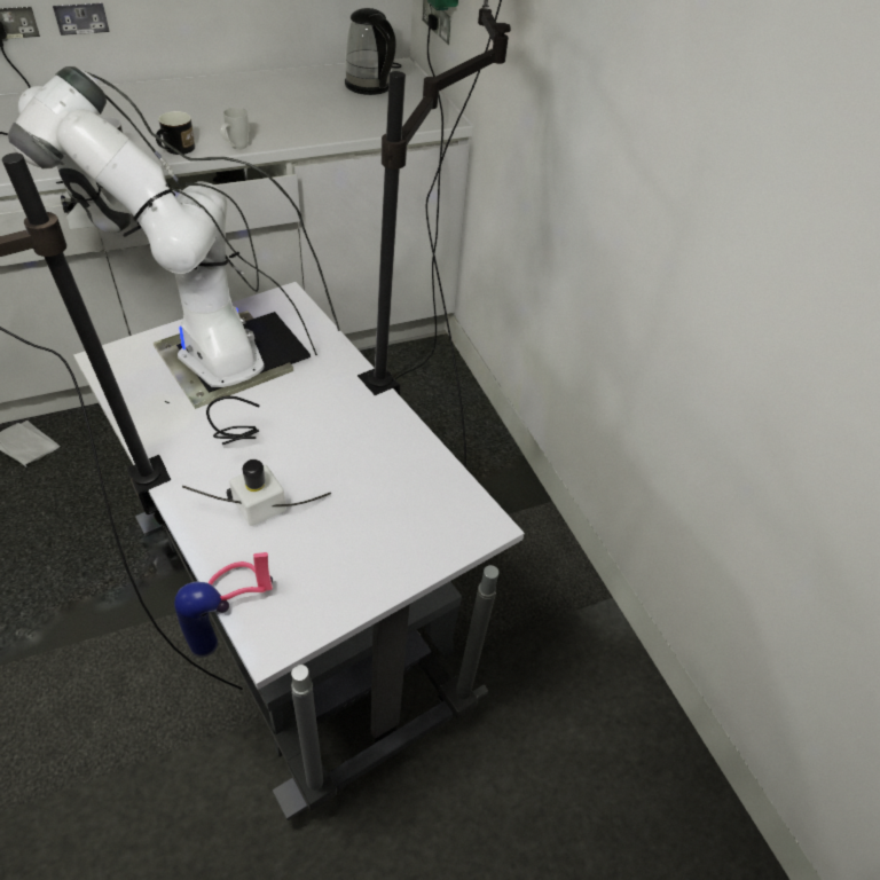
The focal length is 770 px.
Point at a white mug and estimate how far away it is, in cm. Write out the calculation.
Location: (240, 132)
Edges: (234, 107), (234, 148)
Span in the image = 148 - 107 = 41 px
Real span ≈ 11.7 cm
Depth = focal length · real span / span in the image = 770 · 11.7 / 41 = 219.7 cm
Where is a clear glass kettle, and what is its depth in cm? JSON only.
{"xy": [379, 41], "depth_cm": 251.7}
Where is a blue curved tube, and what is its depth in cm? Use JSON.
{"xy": [189, 603], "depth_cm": 137.6}
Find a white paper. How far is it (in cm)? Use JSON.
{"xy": [26, 435], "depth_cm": 265.2}
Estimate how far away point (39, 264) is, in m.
2.287
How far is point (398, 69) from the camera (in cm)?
278.9
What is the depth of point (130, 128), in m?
2.351
